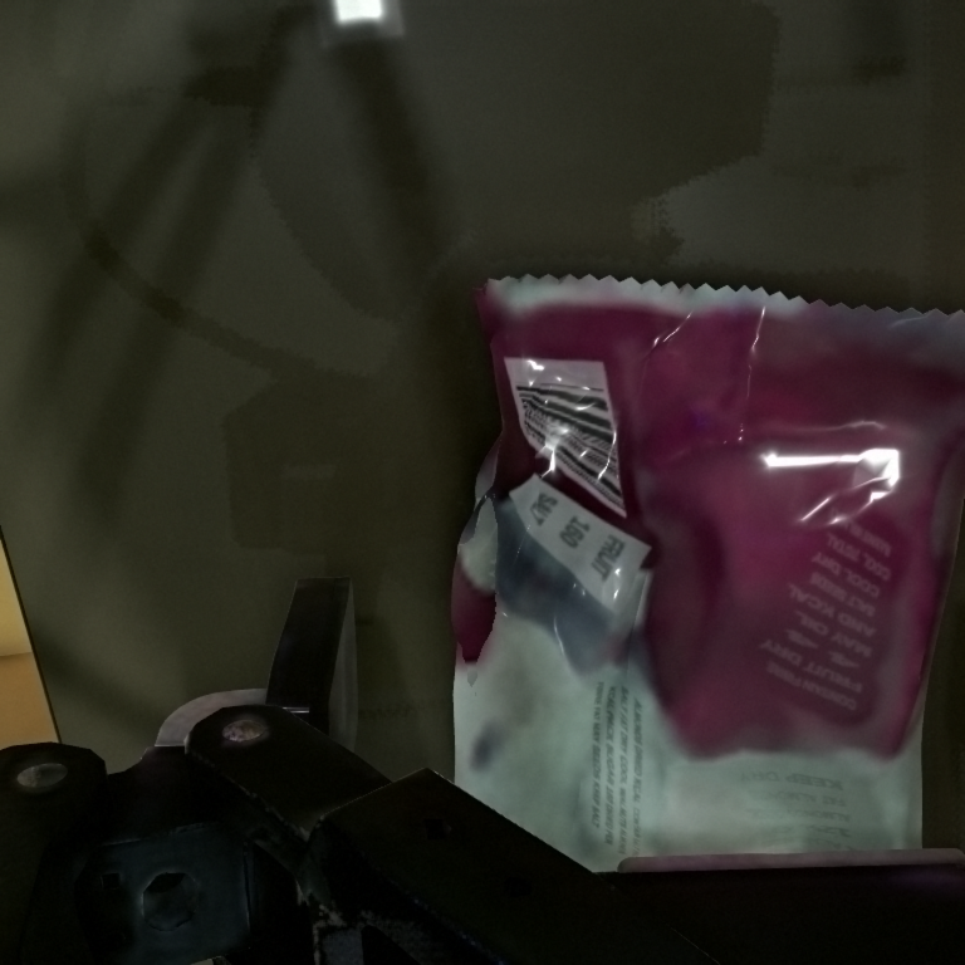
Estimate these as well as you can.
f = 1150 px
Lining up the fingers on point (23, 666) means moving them 6.3 inches left and 3.9 inches down.
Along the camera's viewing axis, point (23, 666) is 13.8 inches out.
